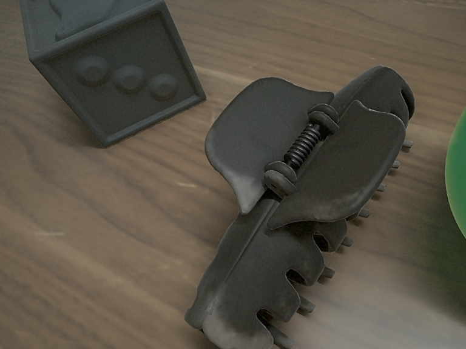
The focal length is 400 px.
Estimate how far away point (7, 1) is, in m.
0.288
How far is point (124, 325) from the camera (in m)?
0.136
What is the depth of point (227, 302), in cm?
9.8
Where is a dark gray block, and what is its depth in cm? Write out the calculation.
Pixel: (105, 62)
Edge pixels: (46, 80), (174, 24)
Apparent span = √((174 − 46)² + (80 − 24)²) = 140 px
True span ≈ 5.3 cm
Distance from the camera = focal length × true span / apparent span = 400 × 5.3 / 140 = 15.1 cm
